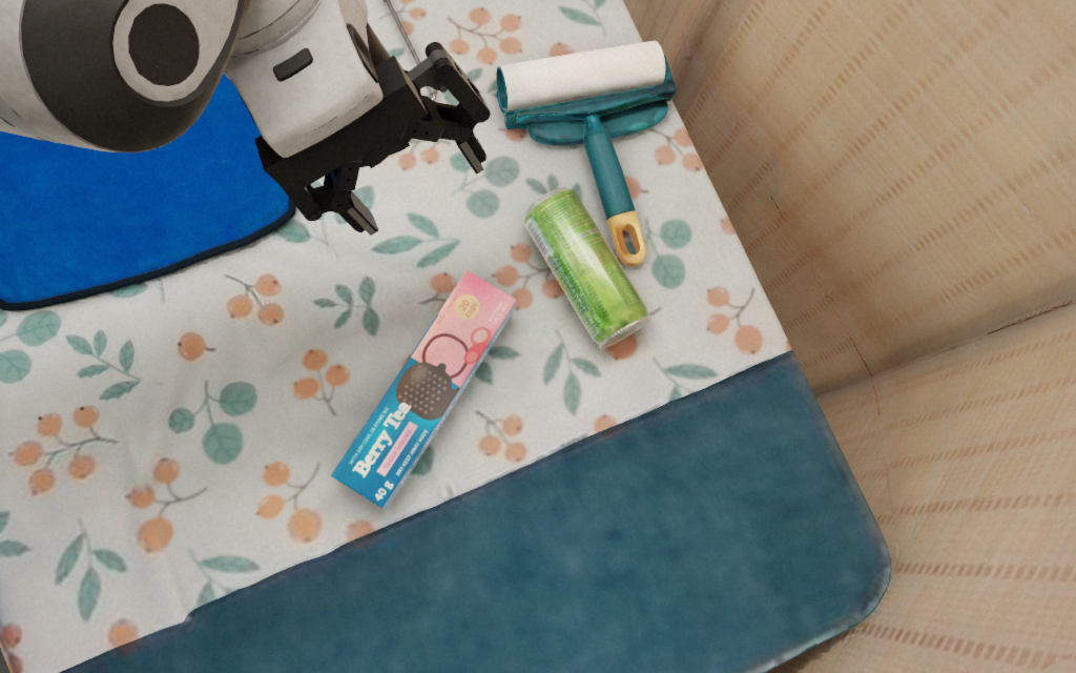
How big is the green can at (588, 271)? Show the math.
True span ≈ 15.1 cm
Edges: (543, 195), (627, 336)
Span in pixels = √((627 − 543)² + (336 − 195)²) = 164 px
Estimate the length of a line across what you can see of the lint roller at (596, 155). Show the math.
True span ≈ 17.4 cm
Edges: (580, 52), (609, 231)
Span in pixels = √((609 − 580)² + (231 − 52)²) = 181 px
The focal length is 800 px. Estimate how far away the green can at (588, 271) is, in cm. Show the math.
Depth = focal length × true span ÷ span in pixels = 800 × 15.1 ÷ 164 = 73.7 cm
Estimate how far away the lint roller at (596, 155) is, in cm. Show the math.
Depth = focal length × true span ÷ span in pixels = 800 × 17.4 ÷ 181 = 76.9 cm
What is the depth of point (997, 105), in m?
0.727
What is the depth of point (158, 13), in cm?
32.3
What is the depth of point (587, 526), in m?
0.702
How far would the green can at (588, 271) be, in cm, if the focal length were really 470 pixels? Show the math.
Depth = focal length × true span ÷ span in pixels = 470 × 15.1 ÷ 164 = 43.3 cm
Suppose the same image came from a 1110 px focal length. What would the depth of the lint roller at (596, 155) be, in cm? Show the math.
Depth = focal length × true span ÷ span in pixels = 1110 × 17.4 ÷ 181 = 106.7 cm
